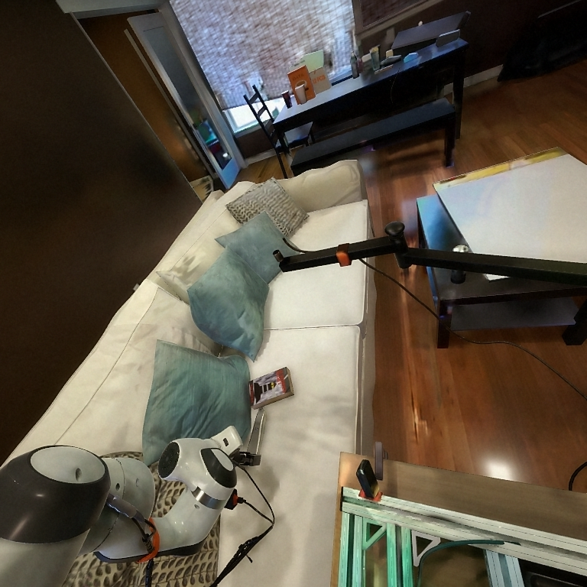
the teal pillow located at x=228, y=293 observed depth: 108.8 cm
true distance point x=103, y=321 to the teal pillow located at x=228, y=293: 163.9 cm
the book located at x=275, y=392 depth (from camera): 94.5 cm
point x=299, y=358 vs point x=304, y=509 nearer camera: Point x=304, y=509
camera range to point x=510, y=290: 98.1 cm
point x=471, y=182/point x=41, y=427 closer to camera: Point x=41, y=427
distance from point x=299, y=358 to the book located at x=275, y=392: 16.3 cm
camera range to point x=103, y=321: 208.9 cm
